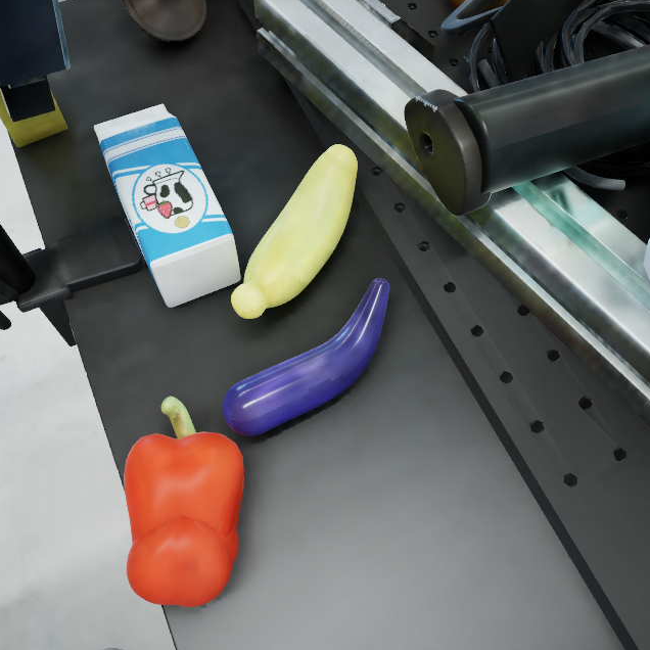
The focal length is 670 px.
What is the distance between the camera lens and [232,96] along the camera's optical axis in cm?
38.7

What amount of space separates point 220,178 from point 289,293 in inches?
3.72

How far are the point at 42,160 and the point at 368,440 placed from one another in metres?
0.232

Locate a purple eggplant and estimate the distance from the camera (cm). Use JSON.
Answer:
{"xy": [253, 416], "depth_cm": 27.6}

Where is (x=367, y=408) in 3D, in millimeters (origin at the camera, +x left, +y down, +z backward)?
(-19, 38, -307)

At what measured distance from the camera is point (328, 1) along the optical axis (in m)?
0.347

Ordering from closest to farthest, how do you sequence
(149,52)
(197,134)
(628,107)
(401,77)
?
(628,107) < (401,77) < (197,134) < (149,52)

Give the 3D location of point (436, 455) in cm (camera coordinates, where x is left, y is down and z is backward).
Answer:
(-5.0, 5.8, -29.8)

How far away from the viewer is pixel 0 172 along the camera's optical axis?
1.250 metres

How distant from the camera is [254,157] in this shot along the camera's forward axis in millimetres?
368

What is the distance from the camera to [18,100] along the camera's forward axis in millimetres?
313

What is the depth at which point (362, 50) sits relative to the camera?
13.68 inches

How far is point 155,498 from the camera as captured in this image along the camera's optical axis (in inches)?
9.61

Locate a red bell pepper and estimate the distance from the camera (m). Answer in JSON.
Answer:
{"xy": [193, 559], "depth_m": 0.239}

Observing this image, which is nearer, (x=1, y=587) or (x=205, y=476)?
(x=205, y=476)

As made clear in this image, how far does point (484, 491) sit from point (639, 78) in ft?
0.605

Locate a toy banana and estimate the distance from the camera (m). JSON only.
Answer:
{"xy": [320, 212], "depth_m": 0.315}

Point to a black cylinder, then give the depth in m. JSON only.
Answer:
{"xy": [572, 100], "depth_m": 0.266}

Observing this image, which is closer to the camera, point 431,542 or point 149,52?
point 431,542

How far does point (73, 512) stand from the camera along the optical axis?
0.980 metres

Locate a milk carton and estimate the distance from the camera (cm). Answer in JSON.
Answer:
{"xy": [146, 187], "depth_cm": 30.5}

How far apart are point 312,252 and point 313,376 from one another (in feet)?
0.198
